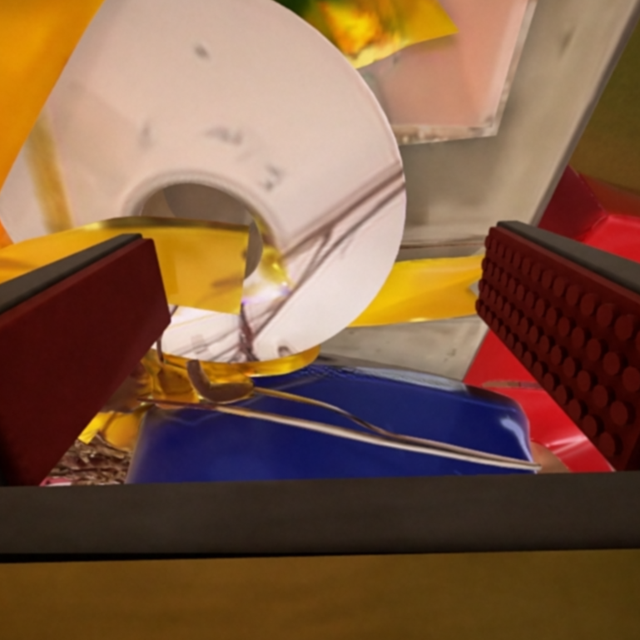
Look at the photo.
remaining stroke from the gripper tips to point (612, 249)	27.2 centimetres
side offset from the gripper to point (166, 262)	4.3 centimetres to the left
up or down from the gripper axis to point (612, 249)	down
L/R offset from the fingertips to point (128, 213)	5.1 centimetres to the left
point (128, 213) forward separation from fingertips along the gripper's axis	0.8 centimetres
